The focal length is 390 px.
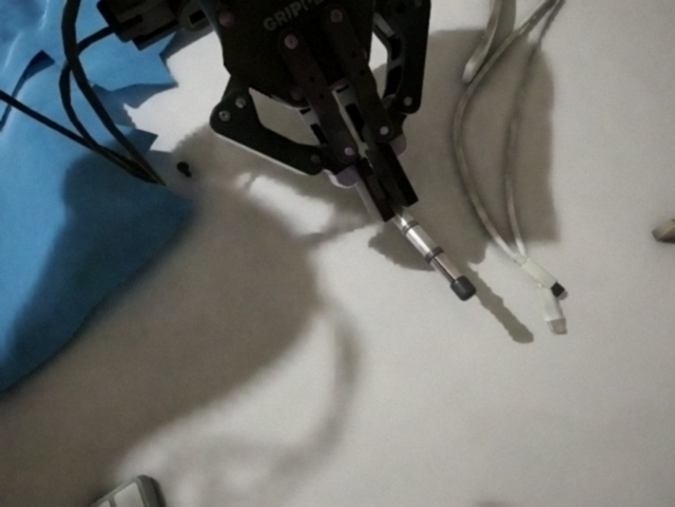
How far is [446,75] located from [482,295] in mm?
197

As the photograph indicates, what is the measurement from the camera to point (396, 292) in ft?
0.881

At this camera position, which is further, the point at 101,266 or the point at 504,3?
the point at 504,3

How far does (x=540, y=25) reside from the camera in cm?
34.6

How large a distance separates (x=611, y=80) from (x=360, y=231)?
0.240 meters

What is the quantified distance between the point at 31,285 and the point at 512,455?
0.349 m

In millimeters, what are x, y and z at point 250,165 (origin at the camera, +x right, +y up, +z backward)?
(-72, 73, -324)

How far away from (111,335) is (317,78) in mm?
230

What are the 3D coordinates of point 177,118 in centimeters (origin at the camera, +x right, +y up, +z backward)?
(-14.5, 12.2, -35.3)

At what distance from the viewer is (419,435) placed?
0.766 feet

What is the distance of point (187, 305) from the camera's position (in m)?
0.282

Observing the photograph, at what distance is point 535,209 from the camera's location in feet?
0.919

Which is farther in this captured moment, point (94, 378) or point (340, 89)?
point (94, 378)

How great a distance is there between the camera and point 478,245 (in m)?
0.275

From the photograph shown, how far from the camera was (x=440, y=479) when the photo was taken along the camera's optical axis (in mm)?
224

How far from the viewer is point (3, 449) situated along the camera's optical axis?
0.258 meters

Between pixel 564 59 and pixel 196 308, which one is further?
pixel 564 59
